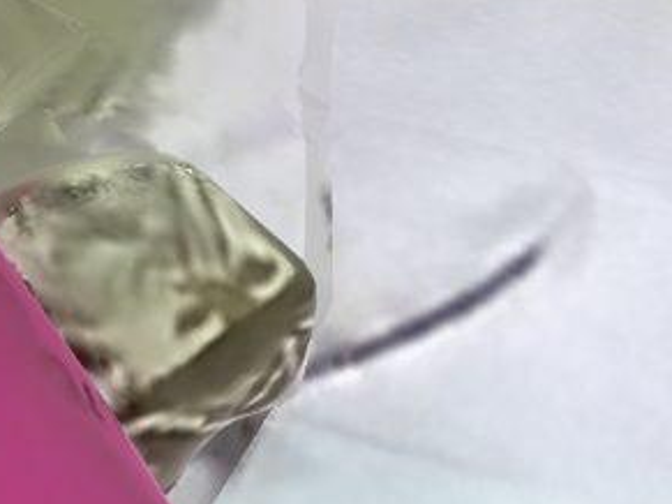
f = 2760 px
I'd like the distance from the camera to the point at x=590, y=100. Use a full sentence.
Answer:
The point at x=590, y=100 is at a depth of 802 mm.
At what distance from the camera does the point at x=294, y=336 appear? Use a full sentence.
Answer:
Along the camera's viewing axis, the point at x=294, y=336 is 716 mm out.
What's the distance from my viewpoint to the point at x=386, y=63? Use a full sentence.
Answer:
From the lens, the point at x=386, y=63 is about 811 mm away.
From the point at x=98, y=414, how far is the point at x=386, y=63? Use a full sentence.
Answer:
Measured in 3D, the distance from the point at x=98, y=414 to the point at x=386, y=63 is 183 mm.
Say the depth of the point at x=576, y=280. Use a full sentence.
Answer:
The scene depth at the point at x=576, y=280 is 753 mm.
